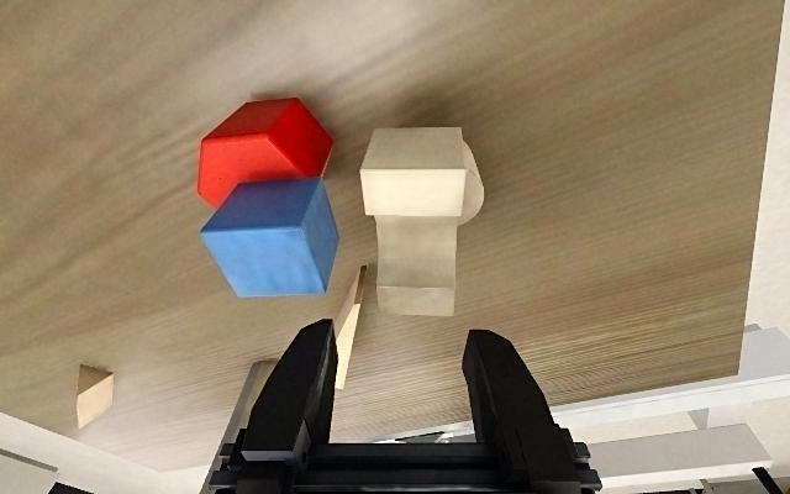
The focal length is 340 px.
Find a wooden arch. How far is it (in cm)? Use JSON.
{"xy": [412, 201], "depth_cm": 9.7}
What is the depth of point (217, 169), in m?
0.115
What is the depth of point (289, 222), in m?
0.095
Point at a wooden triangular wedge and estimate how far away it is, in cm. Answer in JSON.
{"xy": [343, 331], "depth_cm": 18.8}
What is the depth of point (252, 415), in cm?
8.5
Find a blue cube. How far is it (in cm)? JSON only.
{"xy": [294, 236], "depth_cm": 9.5}
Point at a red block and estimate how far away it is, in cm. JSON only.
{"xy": [264, 147], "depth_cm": 10.9}
